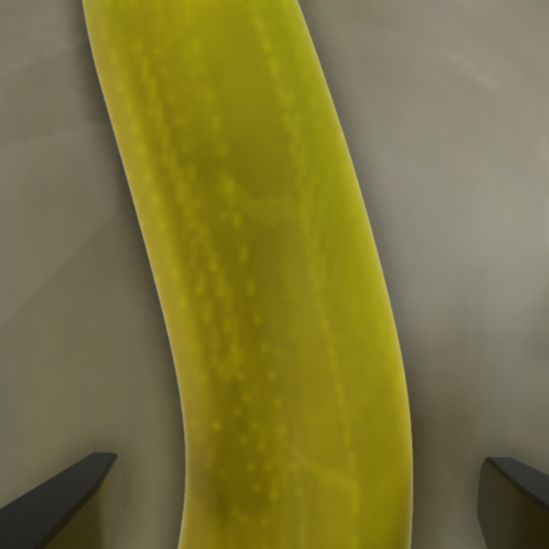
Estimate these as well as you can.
the yellow banana at (x=194, y=89) depth value: 92 millimeters
the yellow banana at (x=194, y=89) / the surface at (x=129, y=385) distance: 61 millimeters
the surface at (x=274, y=345) distance from lens: 93 millimeters
camera depth of the surface at (x=538, y=259): 131 millimeters
estimated depth of the surface at (x=529, y=242): 131 millimeters
camera-to-surface at (x=129, y=385) distance: 129 millimeters
sensor-to-surface at (x=487, y=91) distance: 128 millimeters
the surface at (x=42, y=422) camera distance: 129 millimeters
